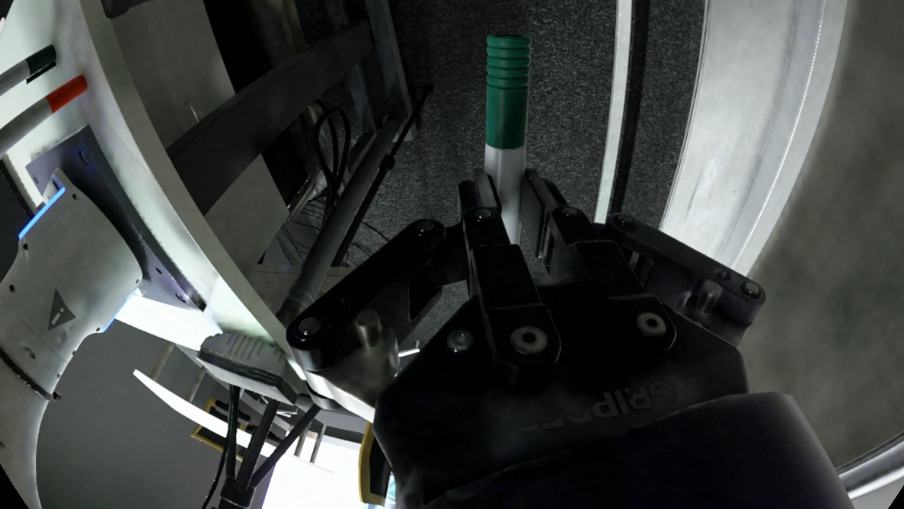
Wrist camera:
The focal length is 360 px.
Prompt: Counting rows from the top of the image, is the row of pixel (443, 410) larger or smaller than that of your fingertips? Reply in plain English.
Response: The row number is larger for pixel (443, 410).

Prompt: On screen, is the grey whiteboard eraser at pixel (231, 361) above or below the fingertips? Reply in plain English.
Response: In the photo, the grey whiteboard eraser at pixel (231, 361) is below the fingertips.

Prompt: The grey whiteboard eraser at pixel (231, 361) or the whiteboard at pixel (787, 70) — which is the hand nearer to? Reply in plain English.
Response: Comparing distances from the fingertips to the grey whiteboard eraser at pixel (231, 361) and to the whiteboard at pixel (787, 70), the shorter one belongs to the whiteboard.

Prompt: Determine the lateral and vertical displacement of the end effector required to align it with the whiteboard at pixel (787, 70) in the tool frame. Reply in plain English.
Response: The alignment correction needed for the whiteboard at pixel (787, 70) in the end effector's frame is 7.8 inches right and 2.8 inches up.

